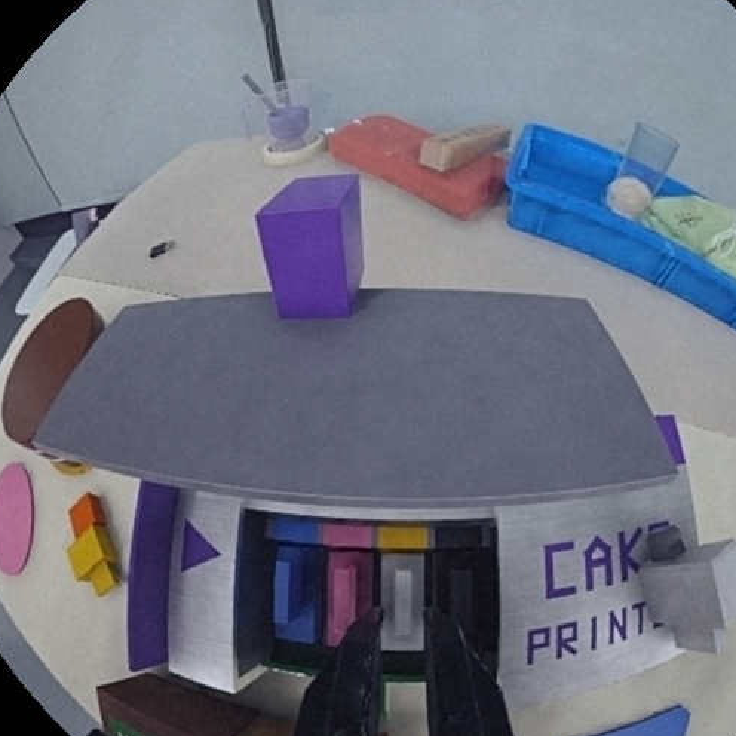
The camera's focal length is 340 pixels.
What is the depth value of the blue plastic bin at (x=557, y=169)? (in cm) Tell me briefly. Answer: 39.0 cm from the camera.
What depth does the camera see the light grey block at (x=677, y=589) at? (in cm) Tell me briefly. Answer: About 6.4 cm.
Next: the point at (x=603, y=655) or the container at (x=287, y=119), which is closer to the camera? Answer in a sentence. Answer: It's the point at (x=603, y=655).
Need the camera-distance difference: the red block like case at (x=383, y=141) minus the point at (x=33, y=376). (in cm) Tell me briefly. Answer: 17.6 cm.
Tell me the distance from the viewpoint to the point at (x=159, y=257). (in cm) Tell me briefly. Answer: Roughly 34.9 cm from the viewpoint.
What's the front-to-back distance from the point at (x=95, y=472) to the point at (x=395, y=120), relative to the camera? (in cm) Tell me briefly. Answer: Looks like 17.3 cm.
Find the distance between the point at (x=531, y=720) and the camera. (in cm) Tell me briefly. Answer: Roughly 10.7 cm.
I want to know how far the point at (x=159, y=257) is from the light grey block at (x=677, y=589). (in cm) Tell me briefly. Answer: Estimated: 50.9 cm.
